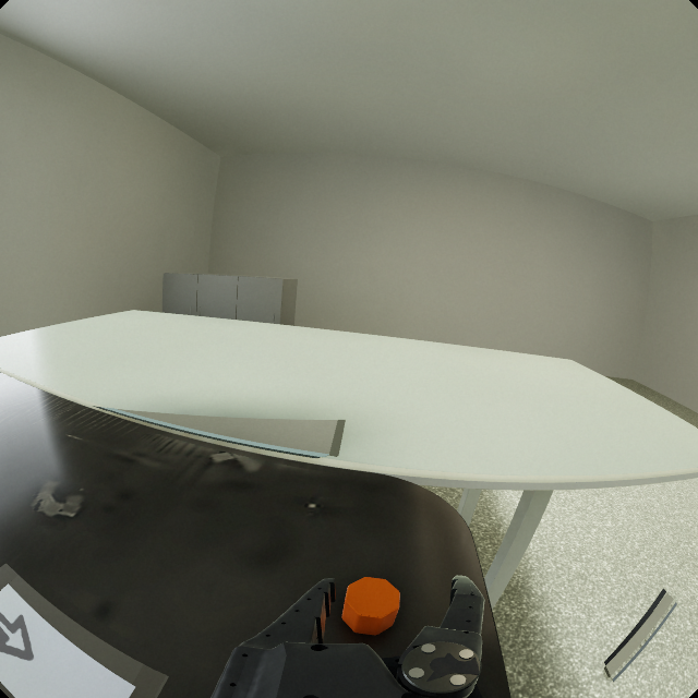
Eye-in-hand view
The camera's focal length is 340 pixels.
What's the range from the camera to the orange octagonal token at <375, 603>?
1. 14 centimeters 2. 26 centimeters 3. 8 centimeters

1

How far away does the point at <477, 543> sit from the point where this was shot?
1. 210 centimeters 2. 108 centimeters 3. 55 centimeters 4. 410 centimeters

2

What's the range from the camera to the point at <243, 483>?
1. 27 centimeters 2. 14 centimeters

1

